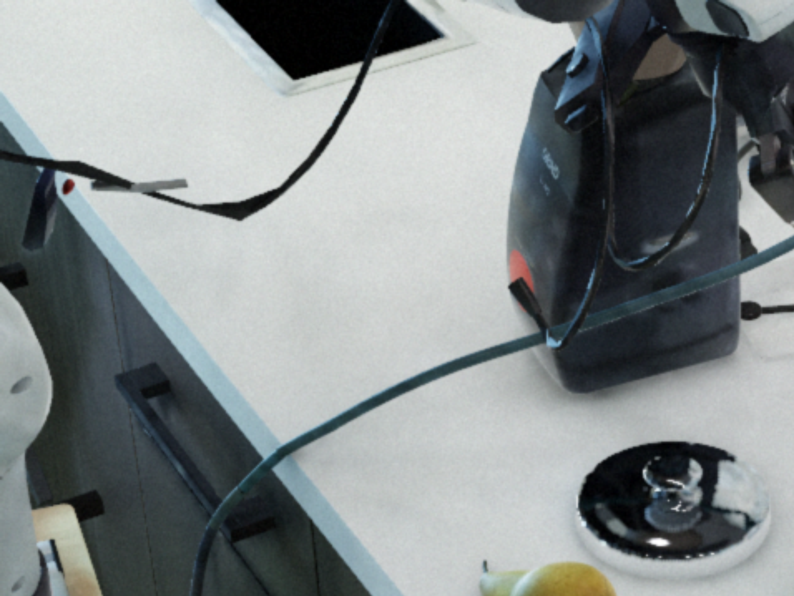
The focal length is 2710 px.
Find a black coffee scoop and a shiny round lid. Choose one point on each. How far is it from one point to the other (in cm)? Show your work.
Black coffee scoop: pixel (749, 312), depth ≈ 199.1 cm
Shiny round lid: pixel (655, 488), depth ≈ 179.9 cm
Gap in the image plane ≈ 14.2 cm
Depth gap = 199.1 - 179.9 = 19.2 cm
Straight-line distance = sqrt(gap in the image plane^2 + depth gap^2) = sqrt(14.2^2 + 19.2^2) = 23.9 cm
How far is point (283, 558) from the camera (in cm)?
202.2
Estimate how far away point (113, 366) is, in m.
2.30
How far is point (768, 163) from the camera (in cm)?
157.3
